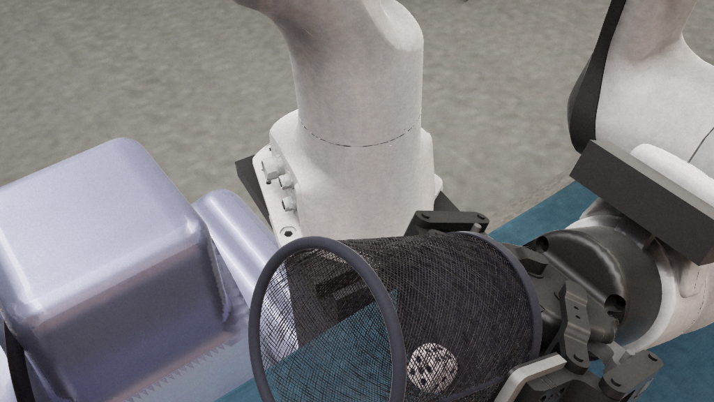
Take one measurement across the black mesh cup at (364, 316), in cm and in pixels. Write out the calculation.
Actual size: about 12.8 cm
Opposite edges: (249, 316), (541, 316)
Size in pixels = 541 - 249 = 292 px
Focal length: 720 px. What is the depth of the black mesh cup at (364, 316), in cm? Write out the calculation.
Distance = focal length * actual size / size in pixels = 720 * 12.8 / 292 = 31.6 cm
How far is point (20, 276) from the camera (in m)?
0.682
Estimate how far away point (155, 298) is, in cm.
73.2
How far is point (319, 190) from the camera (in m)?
0.651
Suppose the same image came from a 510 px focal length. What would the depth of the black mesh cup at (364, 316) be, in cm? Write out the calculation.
Distance = focal length * actual size / size in pixels = 510 * 12.8 / 292 = 22.4 cm
